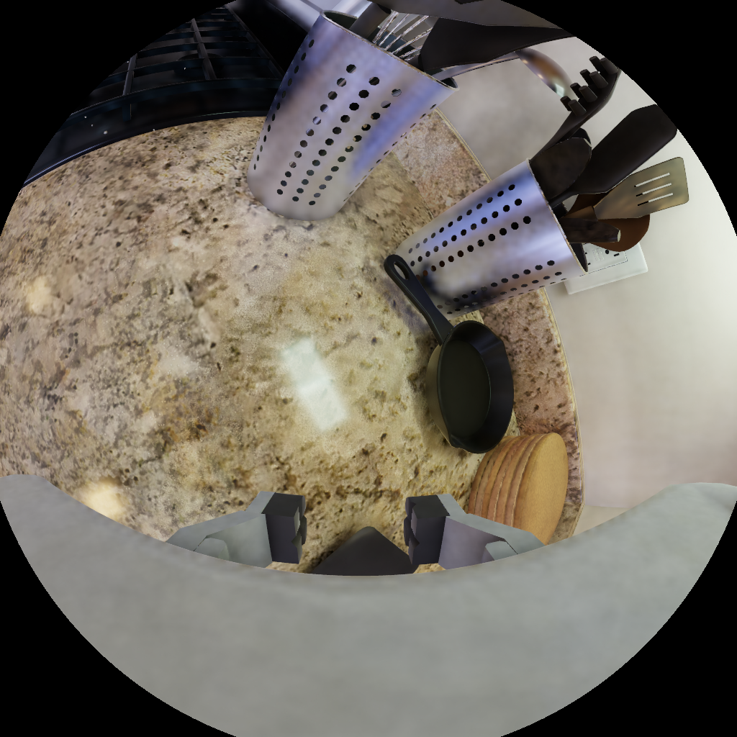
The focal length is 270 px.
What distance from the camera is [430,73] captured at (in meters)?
0.125

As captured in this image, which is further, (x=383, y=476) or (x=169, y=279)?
(x=383, y=476)

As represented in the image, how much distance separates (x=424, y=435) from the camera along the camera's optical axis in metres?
0.277

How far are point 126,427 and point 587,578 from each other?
23.5 cm

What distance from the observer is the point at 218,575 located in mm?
27

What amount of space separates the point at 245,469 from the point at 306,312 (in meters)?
0.139

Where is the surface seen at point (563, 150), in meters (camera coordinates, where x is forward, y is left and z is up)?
(0.113, -0.143, 0.160)

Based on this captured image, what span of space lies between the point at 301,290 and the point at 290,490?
0.555 feet

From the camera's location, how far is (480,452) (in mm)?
274

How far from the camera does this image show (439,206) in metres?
0.331

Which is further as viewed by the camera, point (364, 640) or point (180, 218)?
point (180, 218)

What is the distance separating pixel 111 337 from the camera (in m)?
0.135

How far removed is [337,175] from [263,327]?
0.454 ft

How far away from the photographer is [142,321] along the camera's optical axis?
150mm

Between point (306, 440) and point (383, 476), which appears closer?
point (306, 440)

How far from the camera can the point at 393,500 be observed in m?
0.245

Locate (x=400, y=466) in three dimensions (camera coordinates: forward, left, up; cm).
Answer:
(25.5, -3.2, -9.7)
